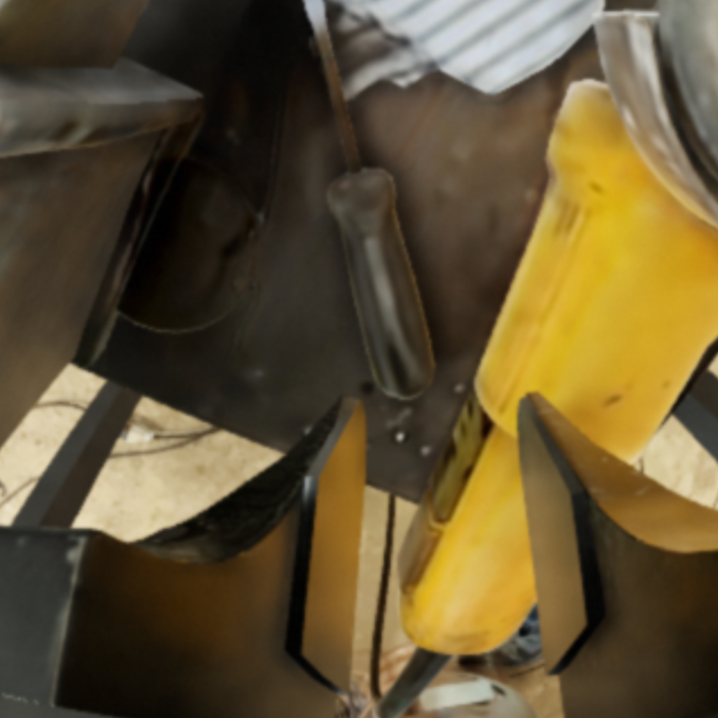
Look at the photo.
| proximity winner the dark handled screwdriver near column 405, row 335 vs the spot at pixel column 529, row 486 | The spot at pixel column 529, row 486. |
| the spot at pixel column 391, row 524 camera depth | 450 mm. |
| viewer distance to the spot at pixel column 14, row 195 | 81 mm. |
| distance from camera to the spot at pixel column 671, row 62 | 103 mm. |
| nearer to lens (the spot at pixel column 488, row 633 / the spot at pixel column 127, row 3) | The spot at pixel column 127, row 3. |
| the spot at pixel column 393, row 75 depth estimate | 178 mm. |
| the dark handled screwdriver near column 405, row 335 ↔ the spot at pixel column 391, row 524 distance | 283 mm. |
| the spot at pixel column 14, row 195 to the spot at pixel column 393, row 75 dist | 130 mm. |
